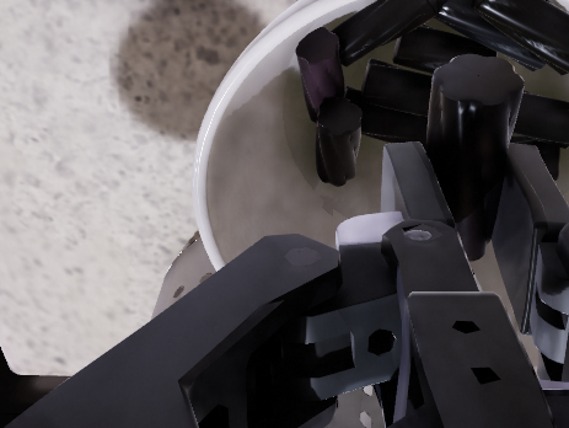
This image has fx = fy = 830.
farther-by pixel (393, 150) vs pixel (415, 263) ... 44 mm.
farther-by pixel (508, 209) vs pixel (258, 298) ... 44 mm.
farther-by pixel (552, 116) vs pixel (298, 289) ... 176 mm.
